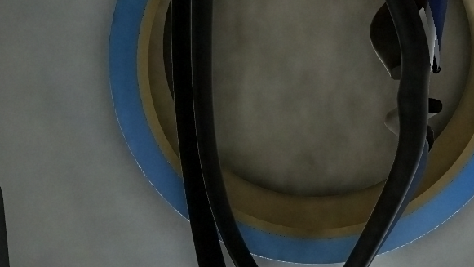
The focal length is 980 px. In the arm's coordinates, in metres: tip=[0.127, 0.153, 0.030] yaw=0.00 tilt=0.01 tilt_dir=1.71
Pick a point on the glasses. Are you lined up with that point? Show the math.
Glasses: at (411, 2)
Where the gripper would land: (266, 111)
Error right in the picture: about 0.029 m
Error up in the picture: about 0.035 m
Picture right, in the arm's axes = (cos(yaw), sin(yaw)) = (cos(0.00), sin(0.00)) = (1.000, 0.000)
Picture up, in the arm's axes = (-sin(yaw), cos(yaw)) = (0.000, 1.000)
Move = error right * picture right + error up * picture up = 0.029 * (1.000, 0.000) + 0.035 * (0.000, 1.000) = (0.029, 0.035) m
Target = tip + move = (0.127, 0.153) + (0.029, 0.035) = (0.156, 0.188) m
Distance to move = sqrt(0.029^2 + 0.035^2) = 0.045 m
Lined up (within 0.02 m)? 0.045 >= 0.02, so no
